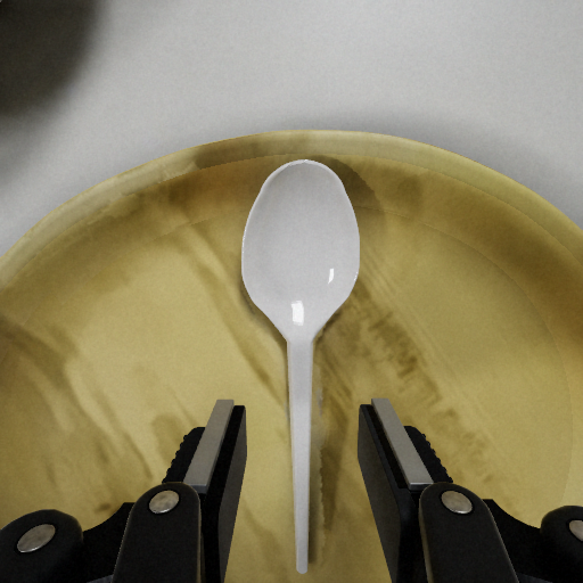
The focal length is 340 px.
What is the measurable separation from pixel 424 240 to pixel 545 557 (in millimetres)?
88

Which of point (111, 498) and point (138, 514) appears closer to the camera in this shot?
point (138, 514)

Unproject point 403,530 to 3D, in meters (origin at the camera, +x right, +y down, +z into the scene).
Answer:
(0.021, 0.044, 0.063)

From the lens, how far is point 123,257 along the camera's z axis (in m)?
0.12

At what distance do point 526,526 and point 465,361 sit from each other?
2.90 inches

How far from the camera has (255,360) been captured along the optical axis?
129mm

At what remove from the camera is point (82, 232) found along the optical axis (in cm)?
10.6

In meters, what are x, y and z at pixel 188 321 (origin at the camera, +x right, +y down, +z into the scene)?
(-0.037, 0.011, 0.125)

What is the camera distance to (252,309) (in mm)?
125

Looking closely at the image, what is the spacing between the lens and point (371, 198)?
4.39 inches

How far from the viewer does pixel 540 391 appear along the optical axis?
0.435ft

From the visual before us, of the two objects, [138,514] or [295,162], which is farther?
[295,162]

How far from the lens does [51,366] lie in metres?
0.13

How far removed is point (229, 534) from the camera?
76 mm

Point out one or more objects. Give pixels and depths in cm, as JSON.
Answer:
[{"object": "white spoon", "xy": [304, 259], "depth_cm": 11.8}]

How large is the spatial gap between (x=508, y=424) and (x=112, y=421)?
15.5 centimetres

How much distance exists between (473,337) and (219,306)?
0.09 meters

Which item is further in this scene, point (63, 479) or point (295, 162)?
point (63, 479)
